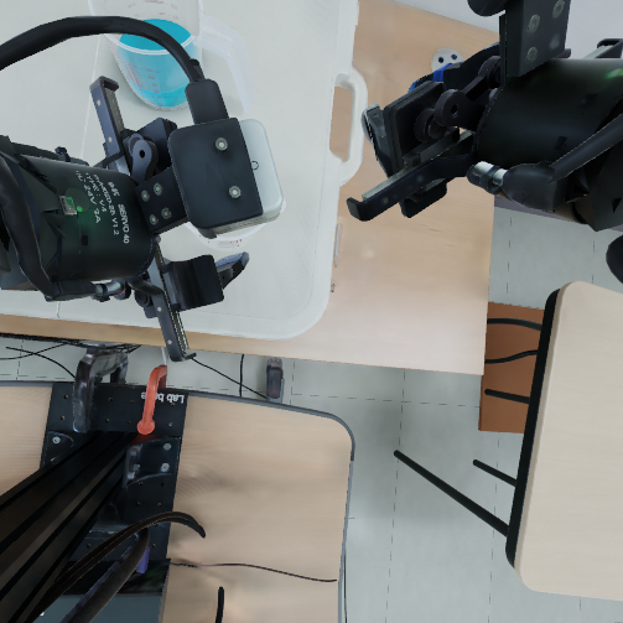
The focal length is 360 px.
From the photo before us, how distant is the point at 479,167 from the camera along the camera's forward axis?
0.517ft

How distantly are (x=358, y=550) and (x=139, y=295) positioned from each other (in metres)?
1.499

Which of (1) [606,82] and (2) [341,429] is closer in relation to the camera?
(1) [606,82]

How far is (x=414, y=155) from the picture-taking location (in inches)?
6.85

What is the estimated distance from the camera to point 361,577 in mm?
1354

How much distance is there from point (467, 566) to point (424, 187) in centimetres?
178.5

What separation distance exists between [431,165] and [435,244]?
551 mm

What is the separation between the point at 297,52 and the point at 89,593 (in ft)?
1.928

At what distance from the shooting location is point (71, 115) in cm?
36.4

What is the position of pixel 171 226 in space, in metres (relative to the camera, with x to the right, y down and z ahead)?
(-0.069, -0.042, 0.176)

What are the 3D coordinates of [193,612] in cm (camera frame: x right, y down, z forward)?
(-18.3, 46.7, 54.2)

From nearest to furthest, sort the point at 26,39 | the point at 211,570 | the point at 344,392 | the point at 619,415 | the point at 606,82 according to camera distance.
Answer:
1. the point at 606,82
2. the point at 26,39
3. the point at 211,570
4. the point at 619,415
5. the point at 344,392

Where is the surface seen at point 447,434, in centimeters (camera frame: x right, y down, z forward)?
(56.4, 51.0, 147.7)

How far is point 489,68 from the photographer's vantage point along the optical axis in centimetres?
16.2

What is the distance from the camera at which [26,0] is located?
14.31 inches

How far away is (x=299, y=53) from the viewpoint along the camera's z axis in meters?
0.422

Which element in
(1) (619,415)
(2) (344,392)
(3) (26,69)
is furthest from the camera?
(2) (344,392)

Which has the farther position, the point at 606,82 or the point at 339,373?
the point at 339,373

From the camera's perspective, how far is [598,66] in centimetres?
13.2

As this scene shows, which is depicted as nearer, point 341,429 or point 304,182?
point 304,182

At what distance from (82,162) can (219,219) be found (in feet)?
0.294

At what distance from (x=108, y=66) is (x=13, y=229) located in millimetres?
352

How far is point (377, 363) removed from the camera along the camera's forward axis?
2.126 ft
